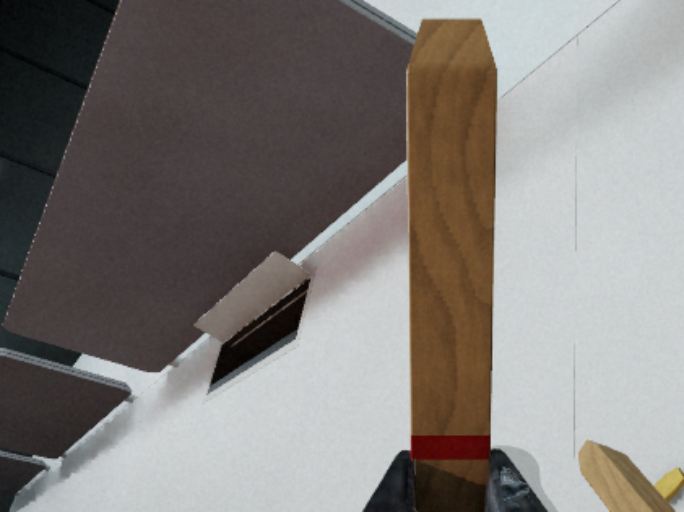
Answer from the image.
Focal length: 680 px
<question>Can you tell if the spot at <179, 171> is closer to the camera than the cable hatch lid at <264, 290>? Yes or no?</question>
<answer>Yes.</answer>
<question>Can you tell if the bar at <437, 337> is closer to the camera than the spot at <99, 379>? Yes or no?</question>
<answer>Yes.</answer>
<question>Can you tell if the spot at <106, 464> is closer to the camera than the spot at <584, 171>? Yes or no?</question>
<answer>No.</answer>
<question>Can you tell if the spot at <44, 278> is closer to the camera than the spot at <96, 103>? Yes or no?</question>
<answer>No.</answer>
